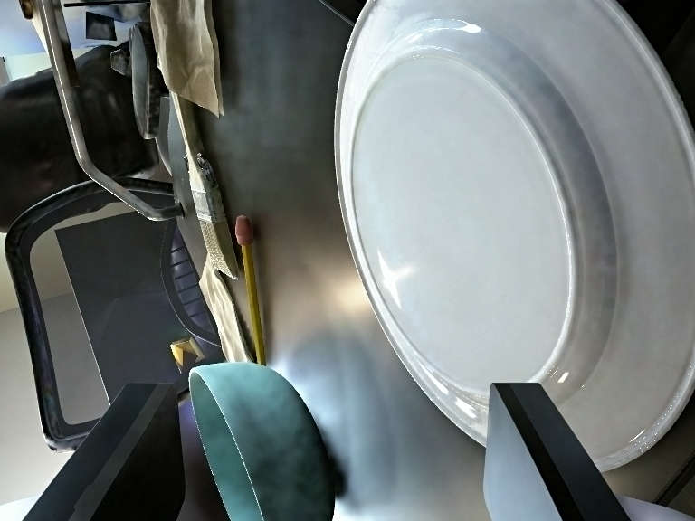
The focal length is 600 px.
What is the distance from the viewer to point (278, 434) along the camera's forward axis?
0.401 metres

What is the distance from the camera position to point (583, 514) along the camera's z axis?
6.4cm

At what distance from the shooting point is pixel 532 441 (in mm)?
78

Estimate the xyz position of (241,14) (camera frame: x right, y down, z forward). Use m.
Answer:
(-0.064, -0.148, 0.360)

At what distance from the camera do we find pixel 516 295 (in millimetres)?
189

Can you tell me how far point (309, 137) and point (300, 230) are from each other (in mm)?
68

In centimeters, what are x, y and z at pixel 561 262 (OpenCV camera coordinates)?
(6.0, 0.1, 16.9)

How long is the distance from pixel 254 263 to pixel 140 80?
72.1 centimetres

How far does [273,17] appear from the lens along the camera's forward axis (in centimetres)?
32.1

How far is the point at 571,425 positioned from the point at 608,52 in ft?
0.377

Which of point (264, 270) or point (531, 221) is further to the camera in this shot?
point (264, 270)

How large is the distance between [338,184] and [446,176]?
10.3cm

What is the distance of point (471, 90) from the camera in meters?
0.181

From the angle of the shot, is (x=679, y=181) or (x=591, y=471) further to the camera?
(x=679, y=181)

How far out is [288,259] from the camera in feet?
1.335

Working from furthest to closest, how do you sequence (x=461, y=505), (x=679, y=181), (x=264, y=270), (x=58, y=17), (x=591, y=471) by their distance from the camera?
(x=58, y=17) > (x=264, y=270) > (x=461, y=505) > (x=679, y=181) > (x=591, y=471)

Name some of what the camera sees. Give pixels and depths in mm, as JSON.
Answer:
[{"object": "yellow writing implement", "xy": [244, 233], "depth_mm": 448}, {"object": "paintbrush", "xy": [201, 192], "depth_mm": 516}, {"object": "beige rectangular sheet", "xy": [214, 300], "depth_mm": 629}, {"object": "teal bowl", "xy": [277, 444], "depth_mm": 397}, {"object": "beige crumpled sheet", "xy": [186, 71], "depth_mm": 441}]

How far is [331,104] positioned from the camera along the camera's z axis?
291 mm
